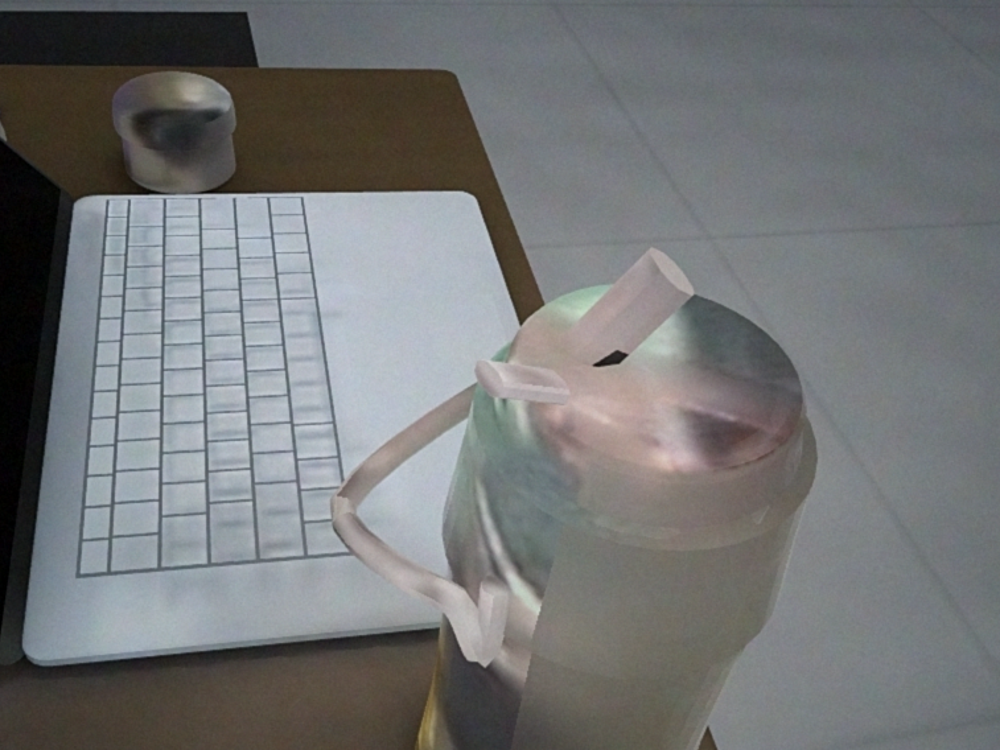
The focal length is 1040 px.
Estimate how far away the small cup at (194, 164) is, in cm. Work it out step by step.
Actual span: about 6.4 cm
Edge pixels: (125, 166), (234, 163)
Span in pixels = sqrt((234 - 125)^2 + (166 - 163)^2) = 109 px
Distance = focal length * actual span / span in pixels = 1040 * 6.4 / 109 = 61.1 cm
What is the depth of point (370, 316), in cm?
55.1
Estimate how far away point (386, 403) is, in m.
0.506
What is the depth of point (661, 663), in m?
0.259
